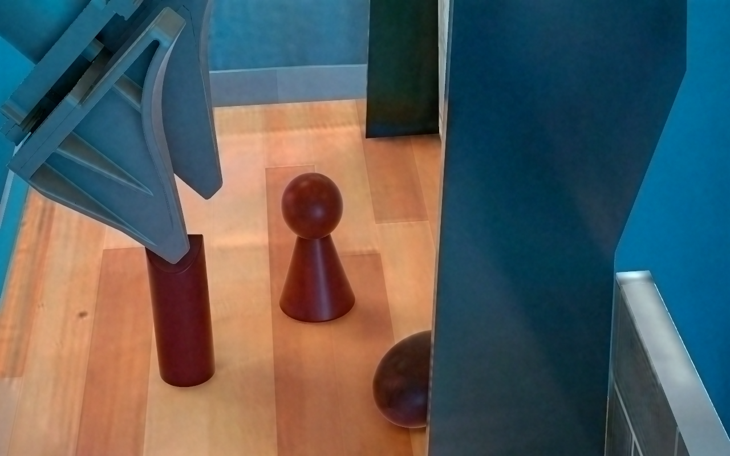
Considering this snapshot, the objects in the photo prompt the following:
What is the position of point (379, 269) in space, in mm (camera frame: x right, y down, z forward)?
(8, 22, 830)

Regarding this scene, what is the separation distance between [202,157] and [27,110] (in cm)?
10.0

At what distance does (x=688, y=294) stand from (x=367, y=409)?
549 mm

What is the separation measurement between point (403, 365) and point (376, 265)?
151 mm

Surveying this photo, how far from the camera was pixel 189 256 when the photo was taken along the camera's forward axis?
711 mm

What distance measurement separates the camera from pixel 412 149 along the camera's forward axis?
94.8 centimetres

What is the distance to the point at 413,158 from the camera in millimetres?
938

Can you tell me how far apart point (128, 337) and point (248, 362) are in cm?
6.6

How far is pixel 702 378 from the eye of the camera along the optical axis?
127.3 cm

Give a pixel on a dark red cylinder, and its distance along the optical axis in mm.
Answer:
(182,332), 726 mm

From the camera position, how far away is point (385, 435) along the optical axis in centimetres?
70.6

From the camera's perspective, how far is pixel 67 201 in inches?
26.42

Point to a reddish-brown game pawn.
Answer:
(316,297)

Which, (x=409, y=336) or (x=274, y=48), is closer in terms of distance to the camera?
(x=409, y=336)

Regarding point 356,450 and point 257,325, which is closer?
point 356,450

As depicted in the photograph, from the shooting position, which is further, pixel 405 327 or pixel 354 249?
pixel 354 249

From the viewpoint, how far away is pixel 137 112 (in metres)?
0.655

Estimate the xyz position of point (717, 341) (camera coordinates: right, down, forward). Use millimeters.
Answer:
(281, 91, 1250)

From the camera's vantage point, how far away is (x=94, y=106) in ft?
2.153
